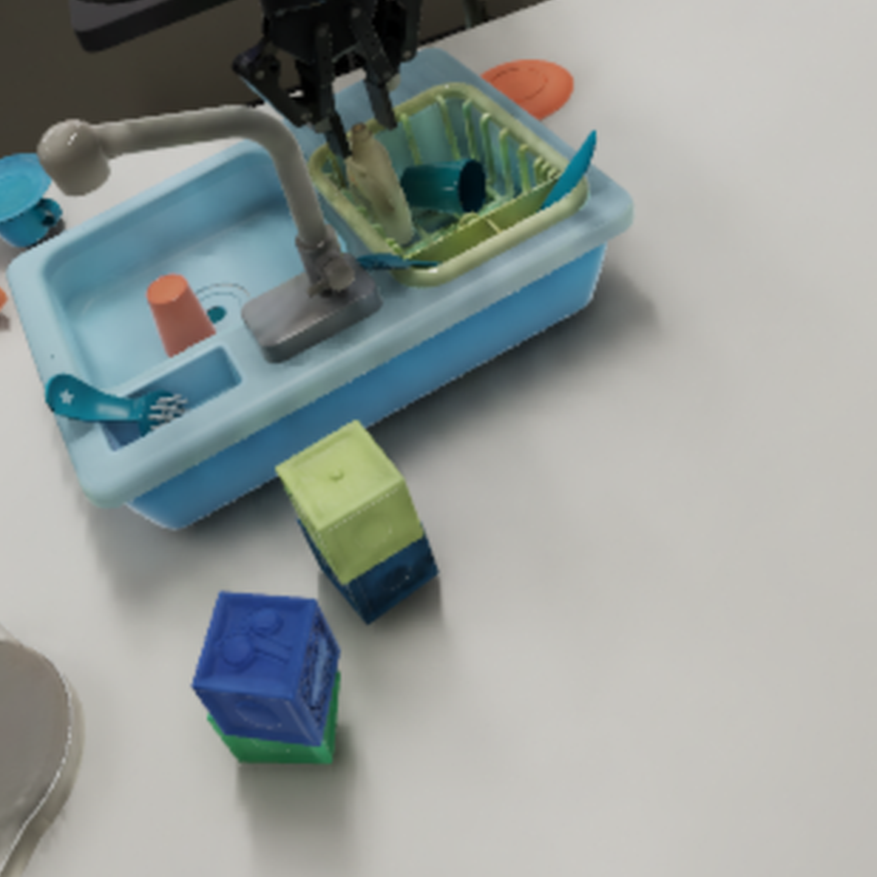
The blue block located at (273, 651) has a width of seventy-one millimetres.
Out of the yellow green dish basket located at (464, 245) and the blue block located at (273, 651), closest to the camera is the blue block.
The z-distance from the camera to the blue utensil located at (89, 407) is six hundred ninety-four millimetres.
